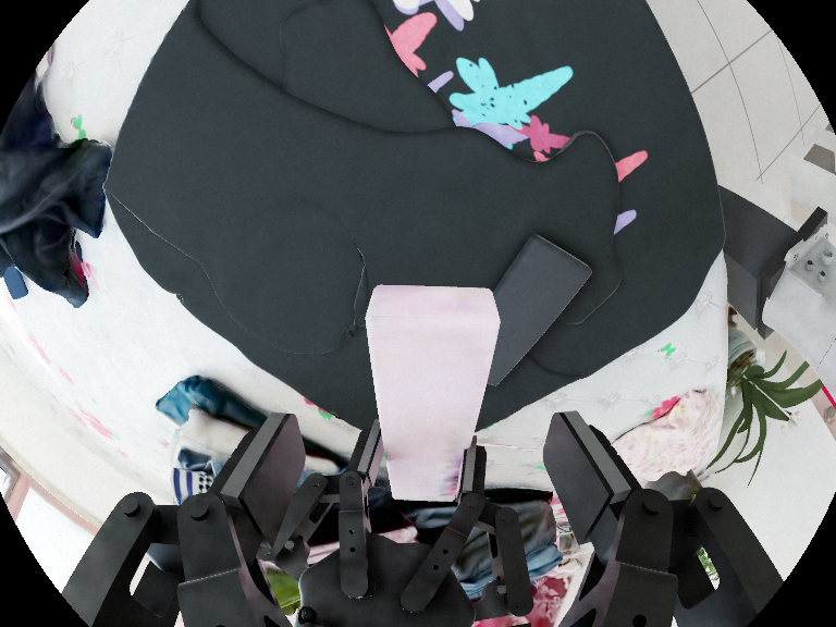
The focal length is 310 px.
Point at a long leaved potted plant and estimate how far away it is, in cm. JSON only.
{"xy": [742, 351], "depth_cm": 66.9}
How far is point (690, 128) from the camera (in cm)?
16.6
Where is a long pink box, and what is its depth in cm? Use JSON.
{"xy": [441, 407], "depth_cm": 14.1}
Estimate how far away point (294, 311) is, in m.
0.291
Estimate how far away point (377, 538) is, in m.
0.123
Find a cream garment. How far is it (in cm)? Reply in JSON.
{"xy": [220, 438], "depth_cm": 37.3}
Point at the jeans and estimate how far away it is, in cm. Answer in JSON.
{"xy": [536, 569], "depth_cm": 45.5}
